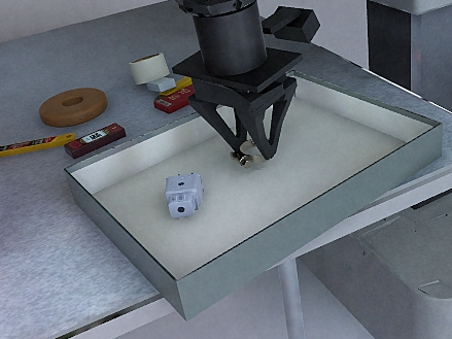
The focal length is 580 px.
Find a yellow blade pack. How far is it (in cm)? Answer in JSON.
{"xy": [51, 142], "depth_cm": 67.8}
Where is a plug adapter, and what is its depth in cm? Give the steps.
Location: (177, 190)
Opposite edges: (164, 196), (201, 194)
Size in the image = sqrt((201 - 164)**2 + (196 - 194)**2) = 37 px
Real size ~ 3.3 cm
Distance from the camera = focal length * real size / size in the image = 580 * 3.3 / 37 = 51.7 cm
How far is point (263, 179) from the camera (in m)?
0.566
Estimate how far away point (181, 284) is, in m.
0.406
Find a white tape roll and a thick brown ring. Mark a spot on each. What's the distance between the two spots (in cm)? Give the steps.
White tape roll: pixel (157, 69), depth ~ 78.6 cm
Thick brown ring: pixel (57, 106), depth ~ 74.1 cm
Gap in the image plane ~ 12.9 cm
Depth gap = 78.6 - 74.1 = 4.5 cm
Total distance = sqrt(gap in the image plane**2 + depth gap**2) = sqrt(12.9**2 + 4.5**2) = 13.7 cm
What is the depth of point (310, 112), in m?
0.675
